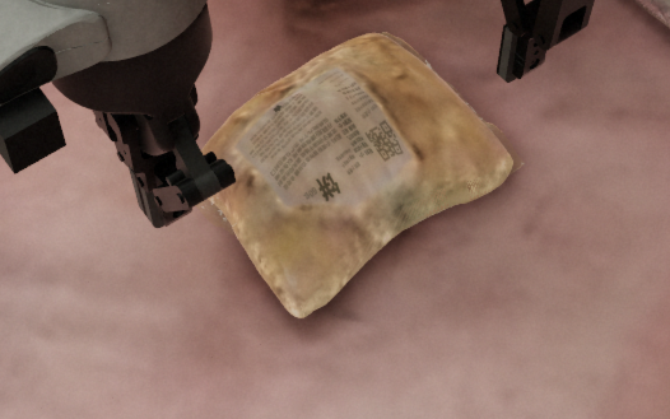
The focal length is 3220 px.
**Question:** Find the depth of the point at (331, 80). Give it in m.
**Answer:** The scene depth at the point at (331, 80) is 1.55 m.

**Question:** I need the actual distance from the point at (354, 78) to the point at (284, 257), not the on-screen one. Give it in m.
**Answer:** The point at (284, 257) lies at a distance from the point at (354, 78) of about 0.10 m.

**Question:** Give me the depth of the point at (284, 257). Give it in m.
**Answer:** Measured from the camera, the point at (284, 257) is 1.51 m away.

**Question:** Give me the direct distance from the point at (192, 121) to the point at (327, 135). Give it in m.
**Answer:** The segment joining the point at (192, 121) and the point at (327, 135) has a length of 0.16 m.

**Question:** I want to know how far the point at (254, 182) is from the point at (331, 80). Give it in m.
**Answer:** The point at (254, 182) and the point at (331, 80) sit about 0.07 m from each other.

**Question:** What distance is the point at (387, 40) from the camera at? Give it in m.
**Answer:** The z-distance from the camera to the point at (387, 40) is 1.59 m.

